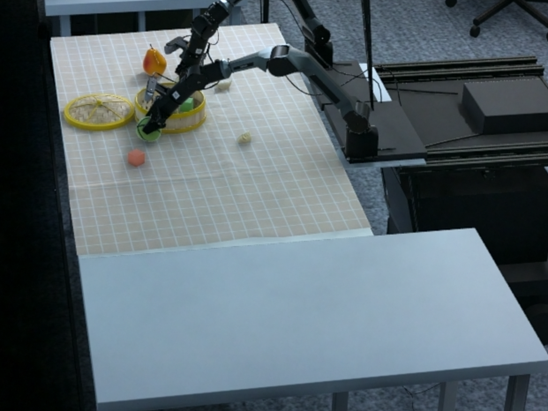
> Please tell me the depth of the yellow rimmed steamer lid at (102, 118) as seen from the camera. Report lengths in m. Digits only.
4.24
> how far away is the black box at (510, 102) from the camera in this shot
Report lengths in m. Digits only.
4.39
> Estimate the true distance between the yellow rimmed steamer lid at (102, 118) and the black box at (510, 102). Report lengths in m. Digits only.
1.28
